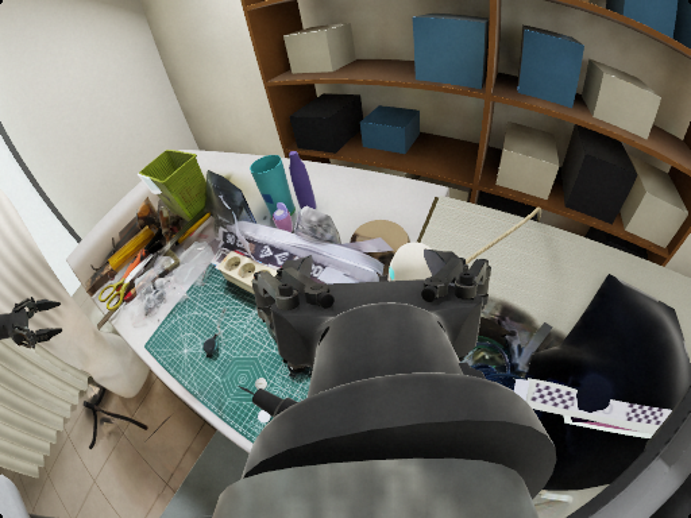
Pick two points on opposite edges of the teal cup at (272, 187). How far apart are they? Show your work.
Physical size ≈ 6.8 cm
Endpoints: (259, 191), (287, 183)
Apparent size = sqrt((287 - 259)^2 + (191 - 183)^2) = 29 px
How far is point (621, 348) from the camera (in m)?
0.30
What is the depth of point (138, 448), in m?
1.01
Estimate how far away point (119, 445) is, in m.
1.01
